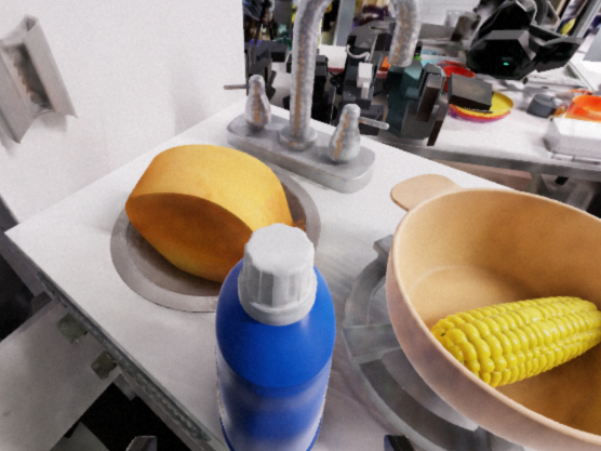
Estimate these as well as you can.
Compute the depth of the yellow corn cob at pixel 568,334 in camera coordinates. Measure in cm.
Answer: 16.5 centimeters.
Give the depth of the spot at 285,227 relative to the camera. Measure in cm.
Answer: 10.7 centimeters.
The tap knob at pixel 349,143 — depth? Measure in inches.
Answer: 11.9 inches.
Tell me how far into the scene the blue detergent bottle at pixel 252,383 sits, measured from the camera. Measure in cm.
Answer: 11.0 centimeters.
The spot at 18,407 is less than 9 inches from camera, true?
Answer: Nope.
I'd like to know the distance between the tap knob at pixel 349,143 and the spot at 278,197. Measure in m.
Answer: 0.087 meters.
